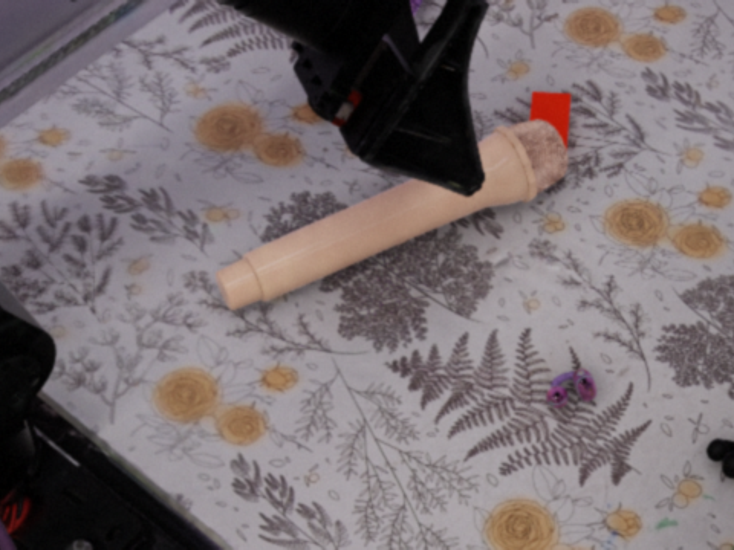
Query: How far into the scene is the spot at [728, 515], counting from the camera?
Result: approximately 982mm
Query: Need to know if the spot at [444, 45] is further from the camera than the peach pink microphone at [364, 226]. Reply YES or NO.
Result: NO
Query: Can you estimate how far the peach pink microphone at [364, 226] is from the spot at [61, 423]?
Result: approximately 218mm
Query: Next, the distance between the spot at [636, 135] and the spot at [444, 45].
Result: approximately 347mm
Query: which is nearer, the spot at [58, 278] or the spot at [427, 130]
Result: the spot at [427, 130]
